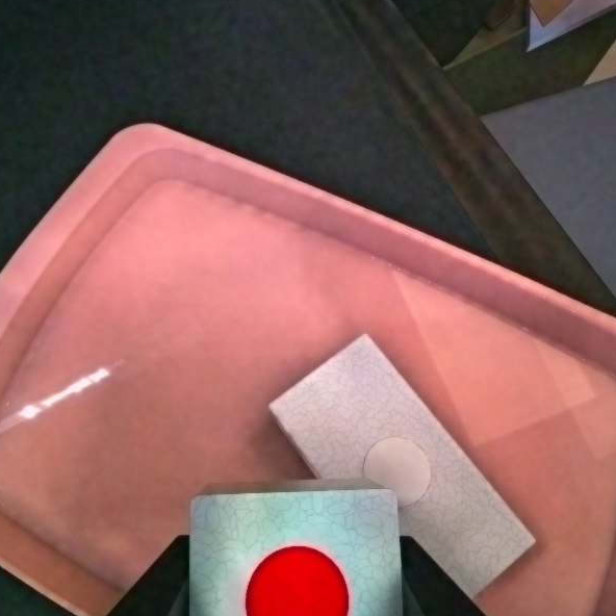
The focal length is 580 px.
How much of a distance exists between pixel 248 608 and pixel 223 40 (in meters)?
0.208

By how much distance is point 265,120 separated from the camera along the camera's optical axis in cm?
22.1

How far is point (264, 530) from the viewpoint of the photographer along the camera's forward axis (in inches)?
4.12

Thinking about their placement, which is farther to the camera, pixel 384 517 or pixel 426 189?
pixel 426 189

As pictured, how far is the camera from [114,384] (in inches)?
7.36

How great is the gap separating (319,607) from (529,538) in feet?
0.256

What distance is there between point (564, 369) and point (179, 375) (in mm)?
126

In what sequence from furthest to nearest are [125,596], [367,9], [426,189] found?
[367,9] > [426,189] > [125,596]

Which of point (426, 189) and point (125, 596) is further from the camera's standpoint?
point (426, 189)

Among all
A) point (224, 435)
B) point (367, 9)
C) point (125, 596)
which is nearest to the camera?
point (125, 596)

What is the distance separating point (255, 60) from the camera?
0.751ft

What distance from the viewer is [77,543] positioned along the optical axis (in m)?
0.173

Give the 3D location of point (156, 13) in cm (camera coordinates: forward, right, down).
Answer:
(23.5, -6.3, -12.2)

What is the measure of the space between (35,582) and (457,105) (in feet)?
0.706

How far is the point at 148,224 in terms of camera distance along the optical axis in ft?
0.669

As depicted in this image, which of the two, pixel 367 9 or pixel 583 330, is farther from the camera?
pixel 367 9

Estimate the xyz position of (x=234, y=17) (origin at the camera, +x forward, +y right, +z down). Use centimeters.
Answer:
(23.5, -3.0, -12.0)

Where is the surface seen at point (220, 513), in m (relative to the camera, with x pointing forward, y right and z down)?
(0.105, -0.016, 0.037)

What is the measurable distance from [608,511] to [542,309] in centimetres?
6.4

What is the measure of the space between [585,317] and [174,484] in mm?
139

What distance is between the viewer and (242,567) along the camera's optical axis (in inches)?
4.06

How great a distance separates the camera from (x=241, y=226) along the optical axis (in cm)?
20.5

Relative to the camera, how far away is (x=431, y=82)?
0.229 metres
